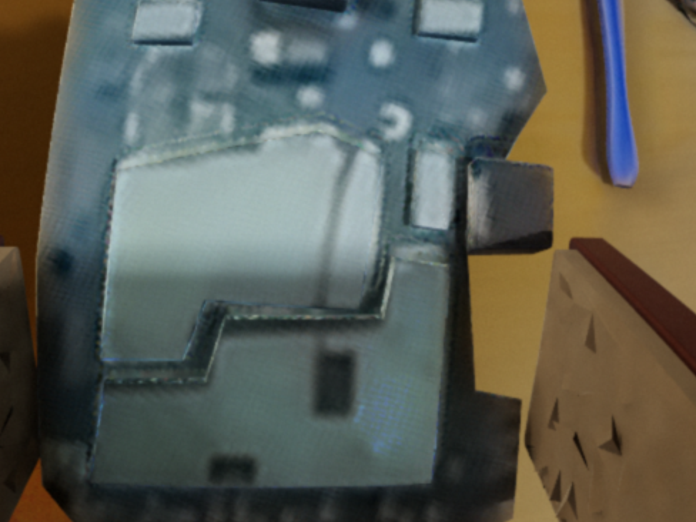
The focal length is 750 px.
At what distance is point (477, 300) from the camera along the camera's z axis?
0.204 m

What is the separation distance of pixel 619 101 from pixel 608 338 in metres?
0.171

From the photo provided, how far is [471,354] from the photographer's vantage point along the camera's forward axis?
0.074m

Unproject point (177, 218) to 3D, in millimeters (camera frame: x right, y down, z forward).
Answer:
(-16, -4, 71)

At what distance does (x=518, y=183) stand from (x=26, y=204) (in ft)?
0.527

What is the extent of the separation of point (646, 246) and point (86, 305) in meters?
0.182

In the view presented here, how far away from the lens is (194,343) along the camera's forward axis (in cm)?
7.1

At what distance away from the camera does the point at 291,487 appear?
2.71 inches

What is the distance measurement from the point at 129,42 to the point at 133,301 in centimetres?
2.8

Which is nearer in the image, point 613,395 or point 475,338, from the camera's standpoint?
point 613,395

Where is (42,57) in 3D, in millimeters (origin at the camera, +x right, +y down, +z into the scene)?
(-88, -59, 198)

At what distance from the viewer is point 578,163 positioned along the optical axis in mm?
211

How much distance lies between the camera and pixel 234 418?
0.226 ft

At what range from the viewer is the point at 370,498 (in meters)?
0.071

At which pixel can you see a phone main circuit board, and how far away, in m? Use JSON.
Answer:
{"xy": [200, 90], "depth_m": 0.074}

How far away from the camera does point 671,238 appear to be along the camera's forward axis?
21.2 cm
